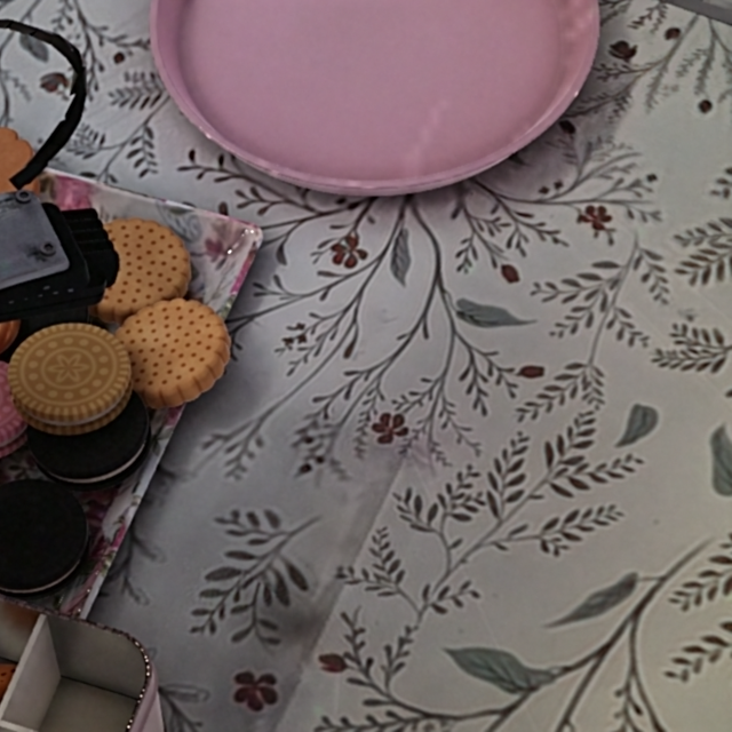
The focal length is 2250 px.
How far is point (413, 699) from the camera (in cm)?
83.9
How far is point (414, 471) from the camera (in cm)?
89.5
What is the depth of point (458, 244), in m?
0.958
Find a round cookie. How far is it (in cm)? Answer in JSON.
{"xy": [180, 372], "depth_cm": 90.4}
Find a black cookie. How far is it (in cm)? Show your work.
Position in the image: (112, 460)
Edges: (35, 466), (150, 428)
Apparent size = sqrt((150 - 35)**2 + (466 - 428)**2) = 121 px
Real size ~ 4.8 cm
Depth = focal length * real size / apparent size = 2250 * 4.8 / 121 = 89.3 cm
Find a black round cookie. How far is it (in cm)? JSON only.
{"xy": [16, 557], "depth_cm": 86.6}
